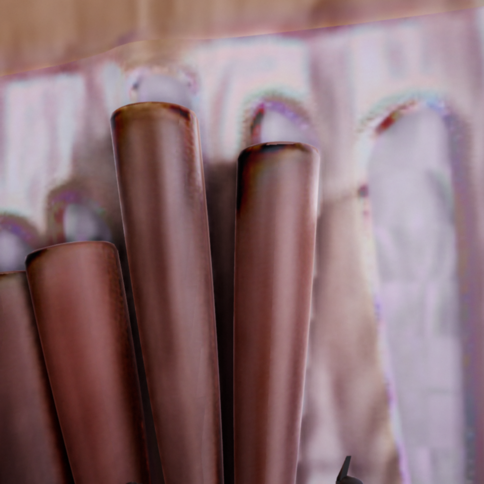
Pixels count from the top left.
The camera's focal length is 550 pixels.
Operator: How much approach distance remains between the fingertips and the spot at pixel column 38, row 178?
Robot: It's 8.3 centimetres.
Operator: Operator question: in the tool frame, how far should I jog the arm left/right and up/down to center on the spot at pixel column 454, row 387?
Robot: The in-plane displacement from the gripper axis to the spot at pixel column 454, row 387 amounts to 5.3 centimetres right and 1.1 centimetres down.
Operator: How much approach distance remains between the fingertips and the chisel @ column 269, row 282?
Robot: It's 4.4 centimetres.
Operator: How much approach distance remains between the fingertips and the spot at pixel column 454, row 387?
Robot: It's 4.2 centimetres.
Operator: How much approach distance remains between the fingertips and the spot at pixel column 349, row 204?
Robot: It's 6.5 centimetres.
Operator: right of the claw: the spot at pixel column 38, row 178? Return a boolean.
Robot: False
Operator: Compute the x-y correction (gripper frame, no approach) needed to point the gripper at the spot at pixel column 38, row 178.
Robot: The in-plane displacement from the gripper axis to the spot at pixel column 38, row 178 amounts to 5.9 centimetres left and 2.8 centimetres up.
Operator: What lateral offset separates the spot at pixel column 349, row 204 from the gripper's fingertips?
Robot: Roughly 2.6 centimetres right for the spot at pixel column 349, row 204.
